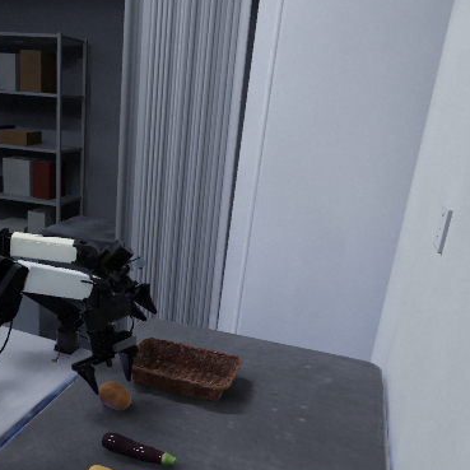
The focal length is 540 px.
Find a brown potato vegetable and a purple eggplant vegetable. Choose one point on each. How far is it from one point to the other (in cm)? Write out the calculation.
Brown potato vegetable: at (116, 398), depth ≈ 126.7 cm
Purple eggplant vegetable: at (148, 455), depth ≈ 109.7 cm
Difference in the image plane ≈ 11.2 cm
Depth difference = 126.7 − 109.7 = 17.0 cm
Distance = √(difference in the image plane² + depth difference²) = √(11.2² + 17.0²) = 20.4 cm
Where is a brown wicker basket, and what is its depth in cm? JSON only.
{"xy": [208, 385], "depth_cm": 131.9}
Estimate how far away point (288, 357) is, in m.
1.639
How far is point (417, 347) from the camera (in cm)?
115.6
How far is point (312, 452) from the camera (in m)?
1.190
